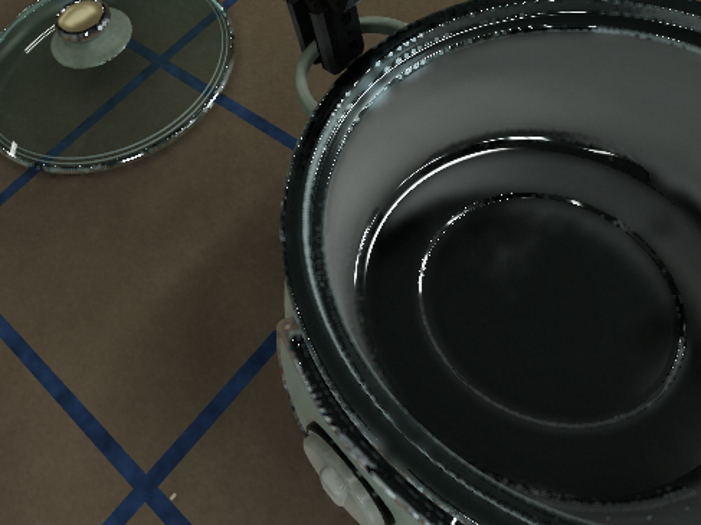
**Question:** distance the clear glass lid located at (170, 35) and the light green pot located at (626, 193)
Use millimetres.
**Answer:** 357

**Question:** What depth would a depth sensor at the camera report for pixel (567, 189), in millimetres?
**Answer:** 340

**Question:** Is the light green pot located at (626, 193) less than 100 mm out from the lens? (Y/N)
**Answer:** N

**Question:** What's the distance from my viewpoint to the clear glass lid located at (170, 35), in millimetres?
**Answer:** 477

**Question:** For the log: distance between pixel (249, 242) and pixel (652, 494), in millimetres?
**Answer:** 259

